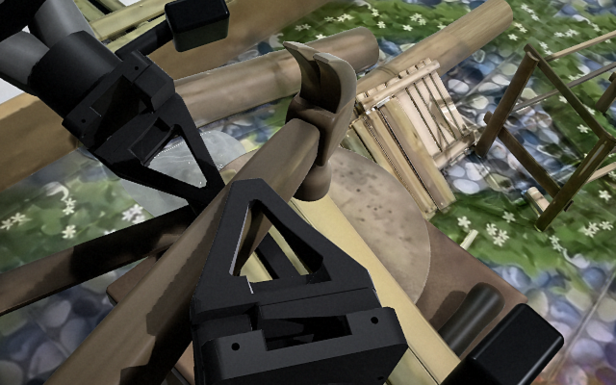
Prompt: What's the distance from my viewpoint to the pale offcut at (540,202) (inches)?
Response: 37.2 inches

Prompt: What's the distance from my viewpoint to the thick pole at (449,38) (inches)?
Response: 42.7 inches

Prompt: What's the distance from my viewpoint to the spot at pixel (509,148) (inches)?
Response: 37.5 inches

